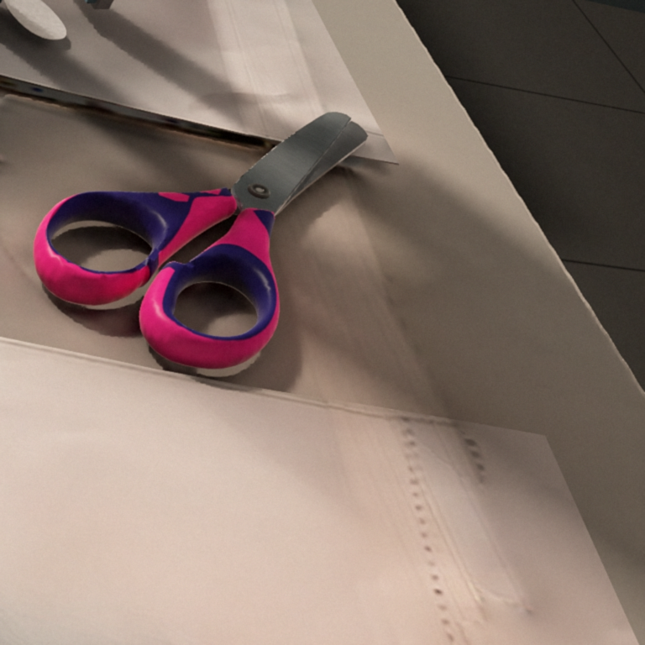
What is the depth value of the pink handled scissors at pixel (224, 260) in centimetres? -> 35.7 centimetres
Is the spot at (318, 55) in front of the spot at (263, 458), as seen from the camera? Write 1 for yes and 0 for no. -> 0
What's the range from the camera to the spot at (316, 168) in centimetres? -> 41.0 centimetres
